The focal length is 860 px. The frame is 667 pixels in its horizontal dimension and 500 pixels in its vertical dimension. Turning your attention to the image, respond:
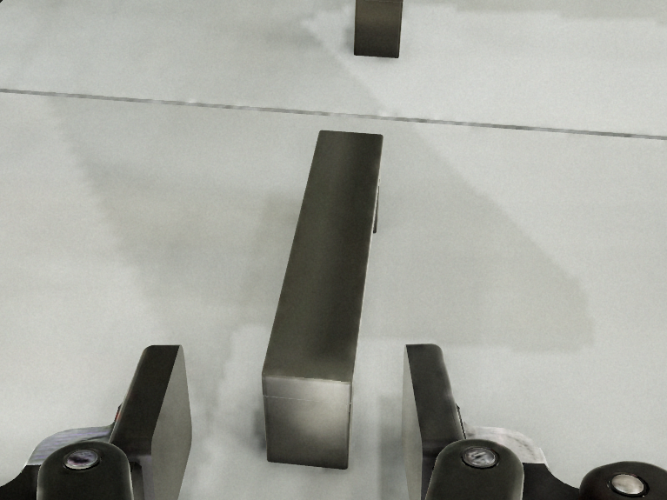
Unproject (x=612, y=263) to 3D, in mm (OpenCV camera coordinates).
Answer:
(69, 3, 213)

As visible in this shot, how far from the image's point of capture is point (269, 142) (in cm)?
25.4

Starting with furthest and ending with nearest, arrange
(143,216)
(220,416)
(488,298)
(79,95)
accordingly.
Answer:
(79,95), (143,216), (488,298), (220,416)

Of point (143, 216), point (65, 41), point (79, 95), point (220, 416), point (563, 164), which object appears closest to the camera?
point (220, 416)

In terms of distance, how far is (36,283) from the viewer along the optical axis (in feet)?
0.665

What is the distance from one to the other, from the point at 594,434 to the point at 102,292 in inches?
4.49

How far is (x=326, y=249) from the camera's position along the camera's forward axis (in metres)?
0.175

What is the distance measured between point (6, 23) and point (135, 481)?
241 millimetres

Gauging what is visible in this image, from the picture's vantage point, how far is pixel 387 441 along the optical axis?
16.8cm

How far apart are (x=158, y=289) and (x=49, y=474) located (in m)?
0.091

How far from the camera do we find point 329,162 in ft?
0.658

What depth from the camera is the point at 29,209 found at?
22.6 centimetres

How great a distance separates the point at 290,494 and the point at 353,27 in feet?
0.672

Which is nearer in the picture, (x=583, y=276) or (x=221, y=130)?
(x=583, y=276)

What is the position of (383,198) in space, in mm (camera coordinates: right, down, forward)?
(13, -14, 233)

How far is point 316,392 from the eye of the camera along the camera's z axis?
0.491ft

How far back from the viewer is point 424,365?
0.490 ft

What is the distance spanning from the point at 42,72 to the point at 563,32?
0.608 ft

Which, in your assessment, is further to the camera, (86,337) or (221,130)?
(221,130)

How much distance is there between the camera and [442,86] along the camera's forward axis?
283mm

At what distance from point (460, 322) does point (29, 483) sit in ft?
0.344

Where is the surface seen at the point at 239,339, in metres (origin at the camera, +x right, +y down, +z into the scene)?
(-0.021, 0.020, 0.189)

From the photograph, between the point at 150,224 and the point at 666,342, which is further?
the point at 150,224
